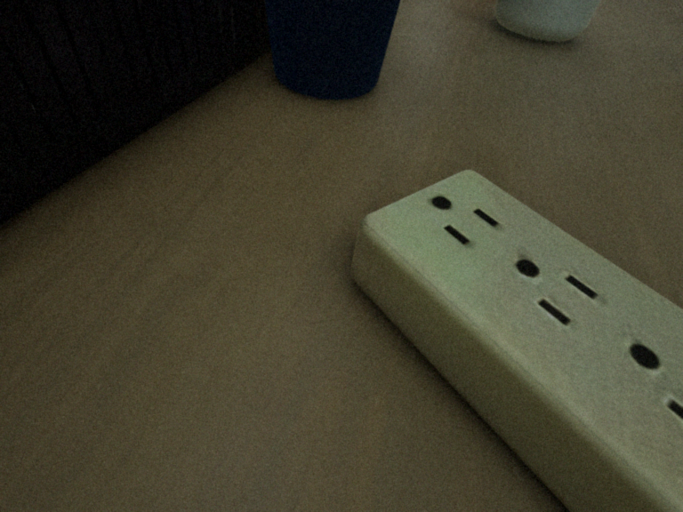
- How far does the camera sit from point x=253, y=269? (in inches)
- 4.6 inches, roughly.
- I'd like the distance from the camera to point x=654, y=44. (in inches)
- Maybe 13.2 inches.
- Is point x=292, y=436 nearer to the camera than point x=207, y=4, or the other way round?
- The nearer one is point x=292, y=436.
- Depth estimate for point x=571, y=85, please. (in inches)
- 9.8 inches, roughly.
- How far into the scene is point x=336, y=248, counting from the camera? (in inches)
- The depth is 5.0 inches.
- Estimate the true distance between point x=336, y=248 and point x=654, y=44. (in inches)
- Somewhere around 15.8 inches.
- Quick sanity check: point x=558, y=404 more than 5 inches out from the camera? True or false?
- false
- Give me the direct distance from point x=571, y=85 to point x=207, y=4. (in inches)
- Around 9.0 inches, point to point.
